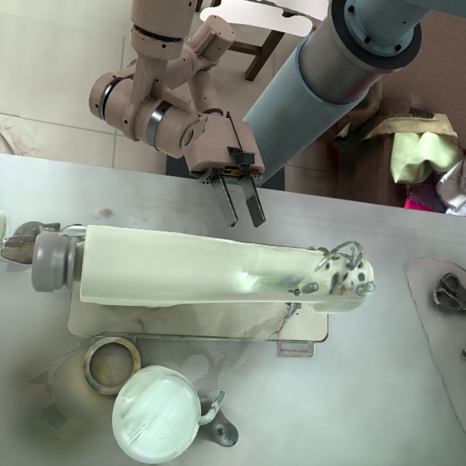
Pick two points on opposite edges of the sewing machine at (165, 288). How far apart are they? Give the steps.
True size ~ 47.7 cm
Opposite edges: (31, 277), (360, 306)
Apparent size = sqrt((360 - 31)**2 + (306 - 277)**2) = 330 px
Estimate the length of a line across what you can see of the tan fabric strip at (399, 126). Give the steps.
True size ~ 37.9 cm
Opposite edges: (333, 139), (447, 118)
Apparent size = sqrt((447 - 333)**2 + (139 - 118)**2) = 116 px
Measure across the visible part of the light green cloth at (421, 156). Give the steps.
True size ~ 22.1 cm
Opposite edges: (390, 158), (463, 154)
Apparent size = sqrt((463 - 390)**2 + (158 - 154)**2) = 73 px
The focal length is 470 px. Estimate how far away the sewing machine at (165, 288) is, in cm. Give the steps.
Depth = focal length * true size / apparent size = 470 * 47.7 / 330 = 67.9 cm
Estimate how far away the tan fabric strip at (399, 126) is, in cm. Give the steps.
Depth = focal length * true size / apparent size = 470 * 37.9 / 116 = 153.6 cm
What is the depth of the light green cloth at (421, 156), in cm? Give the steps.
Depth = focal length * true size / apparent size = 470 * 22.1 / 73 = 142.3 cm
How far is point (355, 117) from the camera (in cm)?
178.3
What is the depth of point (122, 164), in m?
1.654
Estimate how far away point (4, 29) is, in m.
1.625
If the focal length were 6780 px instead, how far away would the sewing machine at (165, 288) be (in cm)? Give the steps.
Depth = focal length * true size / apparent size = 6780 * 47.7 / 330 = 980.0 cm
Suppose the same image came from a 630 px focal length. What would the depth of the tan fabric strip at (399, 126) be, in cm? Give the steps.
Depth = focal length * true size / apparent size = 630 * 37.9 / 116 = 205.8 cm
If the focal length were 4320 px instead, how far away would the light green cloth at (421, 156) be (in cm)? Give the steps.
Depth = focal length * true size / apparent size = 4320 * 22.1 / 73 = 1307.8 cm
